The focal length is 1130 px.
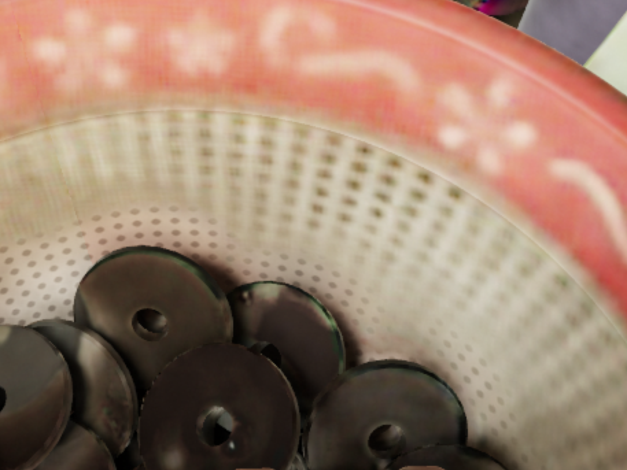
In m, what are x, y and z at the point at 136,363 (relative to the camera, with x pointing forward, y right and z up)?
(0.216, -0.034, -0.025)

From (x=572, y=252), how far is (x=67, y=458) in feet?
0.323

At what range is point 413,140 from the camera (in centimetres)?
17.9

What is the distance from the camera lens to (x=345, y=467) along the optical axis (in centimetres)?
21.2

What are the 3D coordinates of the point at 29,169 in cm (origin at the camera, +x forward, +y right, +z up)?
(18.7, -4.8, 1.1)

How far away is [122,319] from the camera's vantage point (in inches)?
8.33

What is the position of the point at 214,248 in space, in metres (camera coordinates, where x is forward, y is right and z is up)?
(0.216, -0.019, -0.003)

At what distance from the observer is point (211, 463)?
201 millimetres

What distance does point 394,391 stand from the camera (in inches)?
8.24

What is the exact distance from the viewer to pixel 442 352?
213 mm

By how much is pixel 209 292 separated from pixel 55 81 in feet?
0.166

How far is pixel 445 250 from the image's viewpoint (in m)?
0.194

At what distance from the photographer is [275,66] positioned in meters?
0.178

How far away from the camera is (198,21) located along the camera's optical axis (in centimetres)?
17.4
